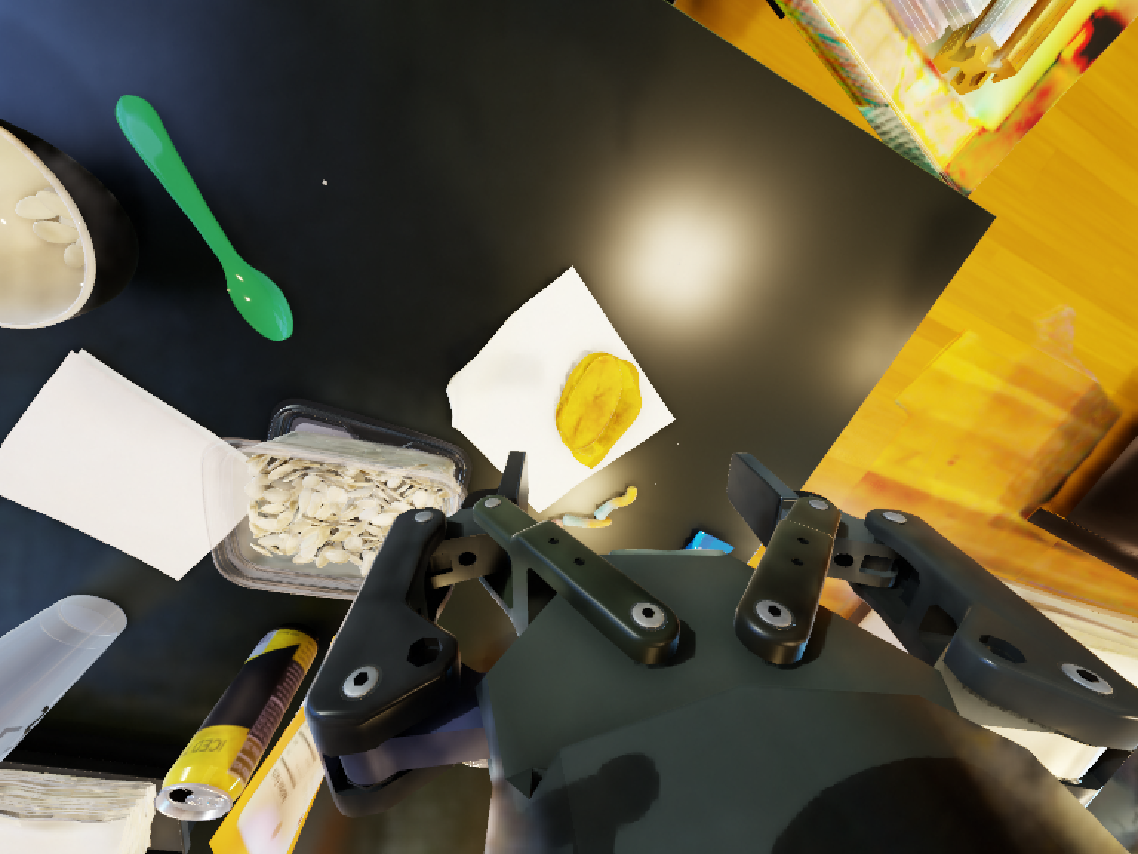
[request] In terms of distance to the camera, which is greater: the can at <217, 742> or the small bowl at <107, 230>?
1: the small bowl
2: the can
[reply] 2
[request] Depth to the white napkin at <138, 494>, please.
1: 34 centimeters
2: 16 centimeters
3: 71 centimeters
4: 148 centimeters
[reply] 1
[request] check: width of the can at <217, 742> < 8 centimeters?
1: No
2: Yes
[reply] 2
